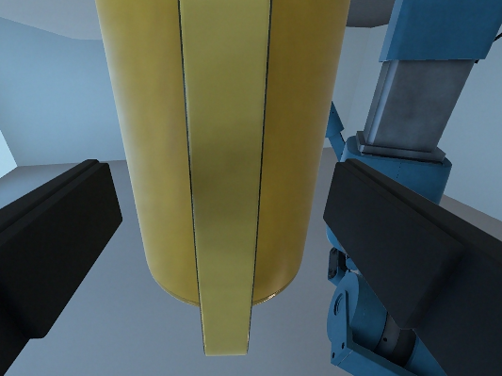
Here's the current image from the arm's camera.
The alignment correction needed for the point at (112, 39) in the end effector's frame is 2.0 inches left and 2.0 inches up.
In the wrist camera image, the vertical offset of the point at (178, 203) from the gripper's pointing line is 1.1 inches down.
According to the wrist camera, the point at (378, 368) sits relative to the claw's center line at 9.2 inches down.
Relative to my fingers, the point at (378, 368) is on my right.
I need to move sideways to line up with the point at (178, 203), and the move is 1.0 inches left.
